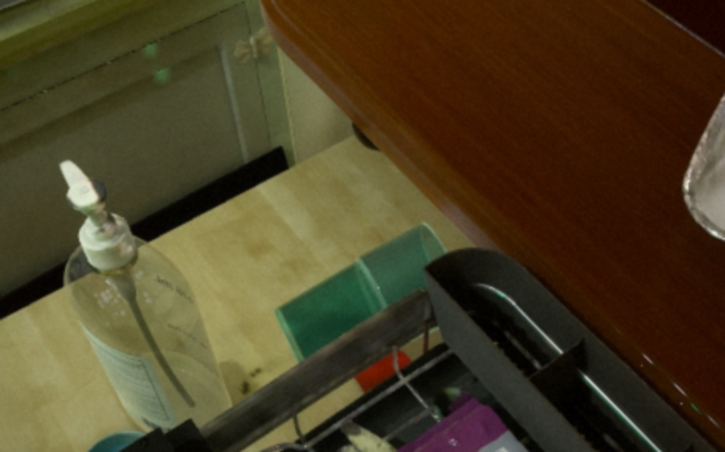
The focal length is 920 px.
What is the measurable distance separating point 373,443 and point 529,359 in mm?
128

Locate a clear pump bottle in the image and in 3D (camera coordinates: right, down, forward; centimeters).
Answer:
[140, 305], at (-14.0, 5.0, 58.7)

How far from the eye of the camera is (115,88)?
125.5 cm

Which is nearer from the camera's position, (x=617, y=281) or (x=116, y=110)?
(x=617, y=281)

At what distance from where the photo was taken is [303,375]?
646 millimetres

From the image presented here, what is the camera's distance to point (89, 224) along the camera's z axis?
1.862 ft

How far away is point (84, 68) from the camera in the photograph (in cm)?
120.9

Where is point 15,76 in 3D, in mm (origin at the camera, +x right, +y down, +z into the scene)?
(-427, -183, 1157)

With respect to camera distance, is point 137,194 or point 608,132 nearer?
point 608,132

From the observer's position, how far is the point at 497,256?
63.1 cm

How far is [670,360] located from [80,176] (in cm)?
38.1

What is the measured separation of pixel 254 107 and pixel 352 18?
25.49 inches

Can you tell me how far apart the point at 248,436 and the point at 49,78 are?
715 millimetres

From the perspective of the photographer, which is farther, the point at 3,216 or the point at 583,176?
the point at 3,216

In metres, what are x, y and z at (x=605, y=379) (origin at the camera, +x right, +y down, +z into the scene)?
(0.159, 0.101, 0.599)

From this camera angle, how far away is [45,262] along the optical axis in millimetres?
1397

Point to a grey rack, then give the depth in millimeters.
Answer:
(583,379), 615 millimeters

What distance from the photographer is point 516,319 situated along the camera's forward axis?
67.2 cm

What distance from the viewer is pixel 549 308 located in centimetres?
61.4
